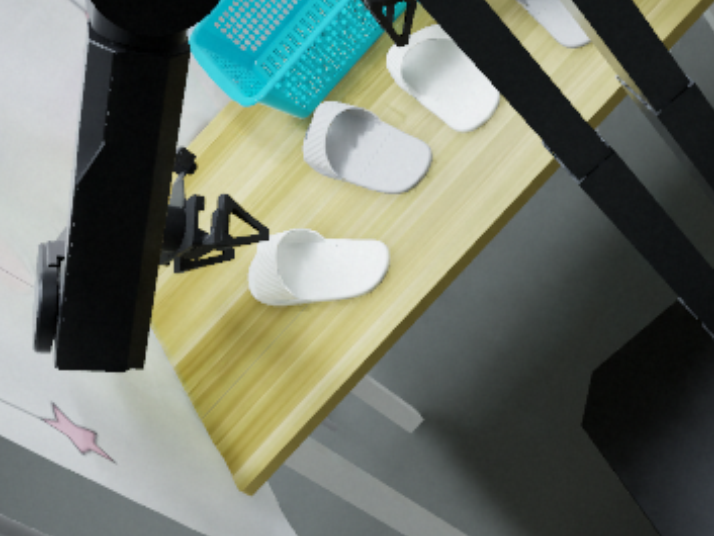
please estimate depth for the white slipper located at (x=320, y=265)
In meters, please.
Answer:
1.57 m, roughly.
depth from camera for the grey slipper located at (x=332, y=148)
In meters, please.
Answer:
Somewhere near 1.67 m.
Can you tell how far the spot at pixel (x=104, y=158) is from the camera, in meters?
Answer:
It's roughly 1.05 m from the lens.
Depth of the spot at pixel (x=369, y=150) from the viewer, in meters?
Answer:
That's 1.62 m.
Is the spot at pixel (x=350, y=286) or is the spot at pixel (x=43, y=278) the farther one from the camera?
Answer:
The farther one is the spot at pixel (x=350, y=286).
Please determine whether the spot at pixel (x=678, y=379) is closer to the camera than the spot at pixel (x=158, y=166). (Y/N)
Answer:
N
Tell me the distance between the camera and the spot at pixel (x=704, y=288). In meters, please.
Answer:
Roughly 1.30 m.
